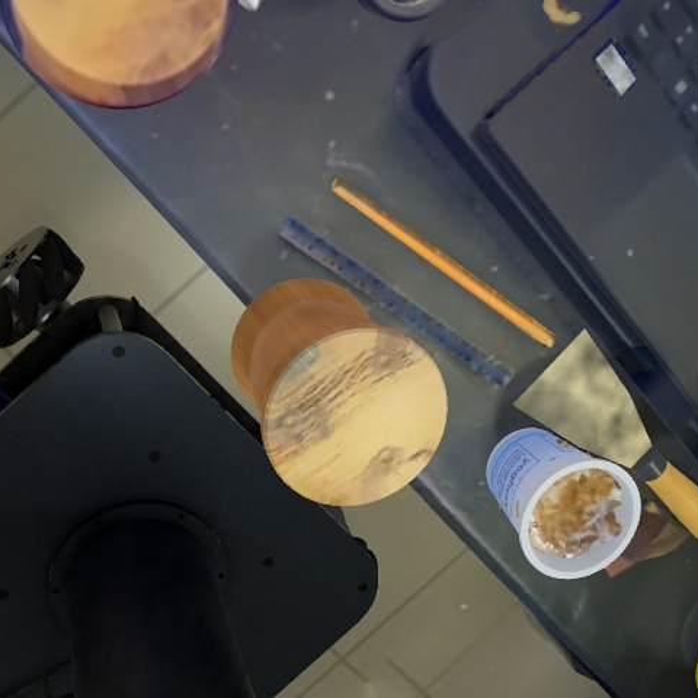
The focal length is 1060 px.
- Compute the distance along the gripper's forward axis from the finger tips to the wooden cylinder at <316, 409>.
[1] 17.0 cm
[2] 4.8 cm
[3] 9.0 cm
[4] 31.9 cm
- [4]
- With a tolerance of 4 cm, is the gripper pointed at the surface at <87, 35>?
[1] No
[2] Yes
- [1]
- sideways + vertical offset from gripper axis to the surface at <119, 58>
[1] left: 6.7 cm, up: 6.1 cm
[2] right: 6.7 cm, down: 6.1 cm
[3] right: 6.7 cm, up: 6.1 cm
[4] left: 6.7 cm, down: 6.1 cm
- [4]
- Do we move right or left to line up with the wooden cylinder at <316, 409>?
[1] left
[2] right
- [2]
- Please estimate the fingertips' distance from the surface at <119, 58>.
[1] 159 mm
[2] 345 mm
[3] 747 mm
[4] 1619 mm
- [2]
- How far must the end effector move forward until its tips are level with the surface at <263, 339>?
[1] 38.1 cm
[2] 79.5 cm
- [1]
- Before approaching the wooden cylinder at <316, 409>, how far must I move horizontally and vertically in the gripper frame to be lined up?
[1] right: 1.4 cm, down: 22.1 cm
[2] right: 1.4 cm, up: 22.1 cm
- [1]
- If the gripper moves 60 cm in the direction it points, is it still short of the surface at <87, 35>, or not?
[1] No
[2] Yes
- [1]
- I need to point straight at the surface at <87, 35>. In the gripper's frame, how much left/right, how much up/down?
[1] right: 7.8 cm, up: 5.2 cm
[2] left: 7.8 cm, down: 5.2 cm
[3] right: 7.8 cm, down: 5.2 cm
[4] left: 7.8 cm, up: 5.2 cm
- [2]
